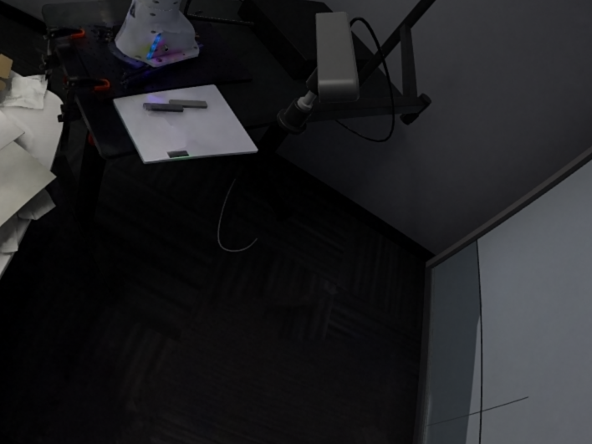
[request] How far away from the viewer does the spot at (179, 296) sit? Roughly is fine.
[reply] 1.6 meters
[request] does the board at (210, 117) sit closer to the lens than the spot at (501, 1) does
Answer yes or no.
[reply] Yes
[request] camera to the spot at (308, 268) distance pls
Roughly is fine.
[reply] 2.1 meters
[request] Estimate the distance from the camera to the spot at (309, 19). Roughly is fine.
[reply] 1.4 meters
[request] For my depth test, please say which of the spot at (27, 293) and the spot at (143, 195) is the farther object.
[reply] The spot at (143, 195)
